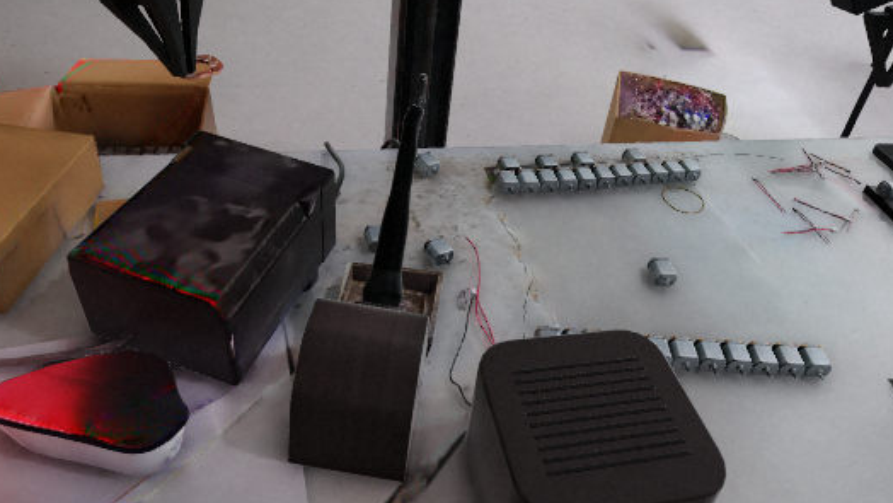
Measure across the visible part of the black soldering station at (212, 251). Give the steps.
True size ≈ 14.4 cm
Opposite edges: (112, 214), (309, 288)
Size in the image = sqrt((309 - 112)^2 + (288 - 214)^2) = 210 px
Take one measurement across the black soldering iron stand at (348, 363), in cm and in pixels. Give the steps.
True size ≈ 6.9 cm
Opposite edges: (298, 355), (422, 377)
Size in the image = sqrt((422 - 298)^2 + (377 - 355)^2) = 126 px
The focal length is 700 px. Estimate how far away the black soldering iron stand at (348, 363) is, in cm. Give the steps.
Depth = focal length * true size / size in the image = 700 * 6.9 / 126 = 38.3 cm
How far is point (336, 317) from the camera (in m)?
0.400
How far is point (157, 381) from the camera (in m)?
0.413
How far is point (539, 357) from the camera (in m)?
0.411
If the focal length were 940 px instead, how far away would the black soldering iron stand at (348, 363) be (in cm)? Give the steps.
Depth = focal length * true size / size in the image = 940 * 6.9 / 126 = 51.5 cm
